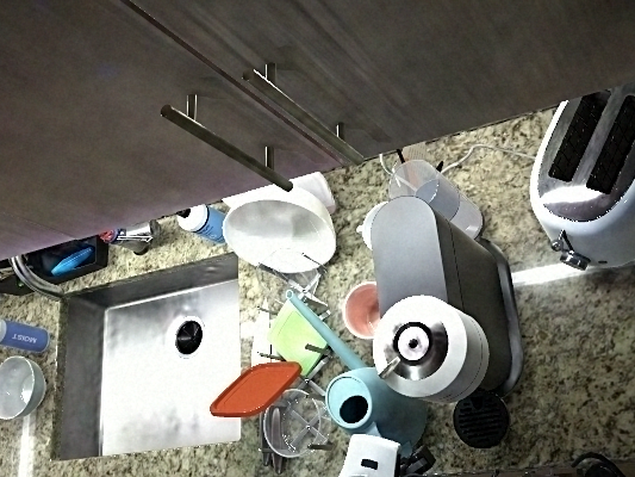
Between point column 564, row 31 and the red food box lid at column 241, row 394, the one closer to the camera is point column 564, row 31.
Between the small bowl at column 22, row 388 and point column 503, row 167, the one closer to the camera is point column 503, row 167.
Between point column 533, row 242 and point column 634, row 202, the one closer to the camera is point column 634, row 202.
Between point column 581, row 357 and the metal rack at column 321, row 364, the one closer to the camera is point column 581, row 357.
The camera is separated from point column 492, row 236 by 1.41 m.
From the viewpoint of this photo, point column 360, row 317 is 1.46 m away.
